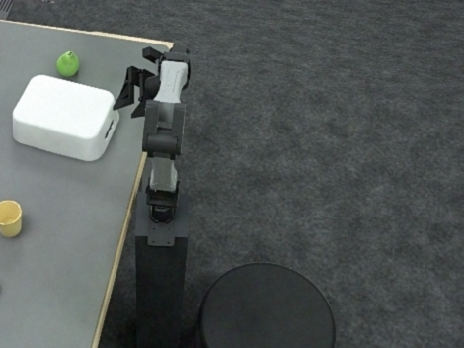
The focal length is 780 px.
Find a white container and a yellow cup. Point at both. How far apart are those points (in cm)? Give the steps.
White container: at (66, 131), depth ~ 218.3 cm
Yellow cup: at (4, 218), depth ~ 208.6 cm
Gap in the image plane ~ 27.5 cm
Depth gap = 218.3 - 208.6 = 9.7 cm
Distance = sqrt(gap in the image plane**2 + depth gap**2) = sqrt(27.5**2 + 9.7**2) = 29.2 cm
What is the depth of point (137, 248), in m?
2.132
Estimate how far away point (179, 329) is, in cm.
251.1
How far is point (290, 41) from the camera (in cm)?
367.9
